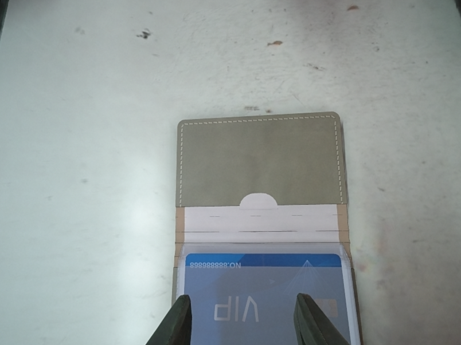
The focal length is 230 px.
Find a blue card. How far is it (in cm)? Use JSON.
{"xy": [281, 260], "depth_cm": 12.4}
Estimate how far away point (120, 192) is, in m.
0.15
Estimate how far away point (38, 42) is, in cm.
19.2
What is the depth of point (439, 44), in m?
0.15
